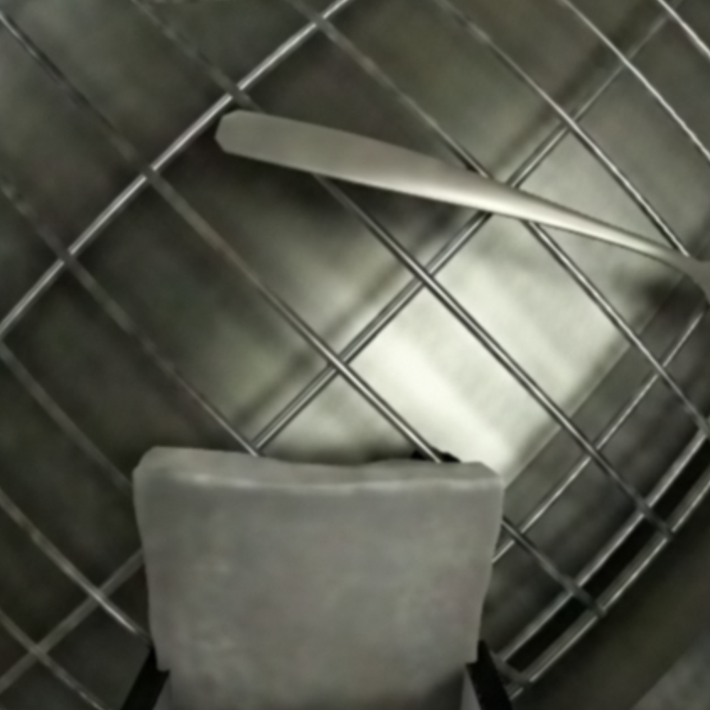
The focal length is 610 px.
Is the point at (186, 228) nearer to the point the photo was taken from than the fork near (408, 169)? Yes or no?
No
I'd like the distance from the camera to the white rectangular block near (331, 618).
111 mm
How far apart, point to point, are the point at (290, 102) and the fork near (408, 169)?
50 mm
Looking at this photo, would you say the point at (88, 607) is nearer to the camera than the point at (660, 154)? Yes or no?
Yes
